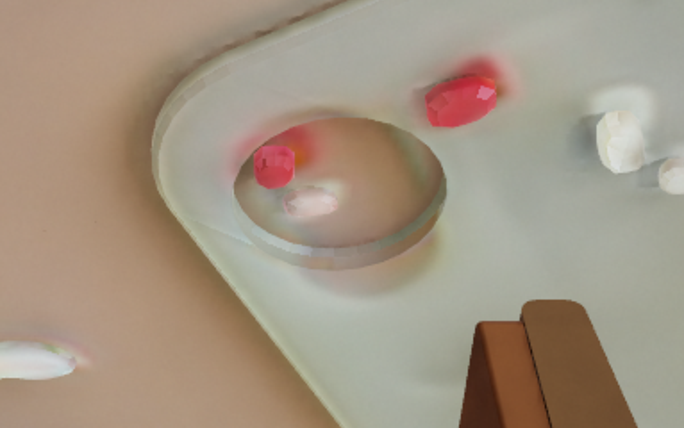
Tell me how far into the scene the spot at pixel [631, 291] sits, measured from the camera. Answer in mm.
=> Approximately 219mm.
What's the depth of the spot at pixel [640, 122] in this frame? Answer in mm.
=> Approximately 194mm.
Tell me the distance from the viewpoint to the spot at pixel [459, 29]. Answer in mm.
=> Approximately 180mm.
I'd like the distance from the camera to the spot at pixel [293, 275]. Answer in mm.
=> Approximately 212mm.
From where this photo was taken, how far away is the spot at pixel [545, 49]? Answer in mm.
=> Approximately 183mm.
